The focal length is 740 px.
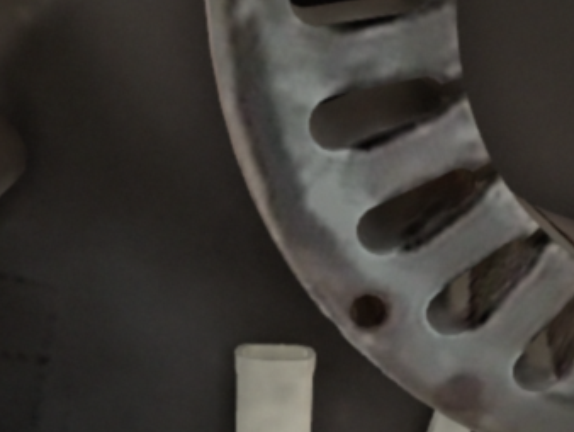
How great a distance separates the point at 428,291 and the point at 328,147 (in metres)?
0.02

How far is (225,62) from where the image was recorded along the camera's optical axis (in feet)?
0.26

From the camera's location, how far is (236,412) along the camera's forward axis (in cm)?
12.4

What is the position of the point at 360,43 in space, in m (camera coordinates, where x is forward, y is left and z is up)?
(0.080, -0.008, 0.018)

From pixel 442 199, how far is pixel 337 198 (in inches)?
0.57

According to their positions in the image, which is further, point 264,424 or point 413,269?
point 264,424

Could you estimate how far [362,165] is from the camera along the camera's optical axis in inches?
3.34

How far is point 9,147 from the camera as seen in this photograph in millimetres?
105

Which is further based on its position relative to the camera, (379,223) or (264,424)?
(264,424)

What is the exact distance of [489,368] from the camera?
3.71 inches

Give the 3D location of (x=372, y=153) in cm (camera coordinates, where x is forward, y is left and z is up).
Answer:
(8.4, -1.0, 0.7)

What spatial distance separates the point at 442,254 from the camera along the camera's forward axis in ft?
0.29

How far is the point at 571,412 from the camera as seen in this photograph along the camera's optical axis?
0.10m

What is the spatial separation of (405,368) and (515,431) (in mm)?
17

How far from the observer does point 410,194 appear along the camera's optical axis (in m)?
0.10
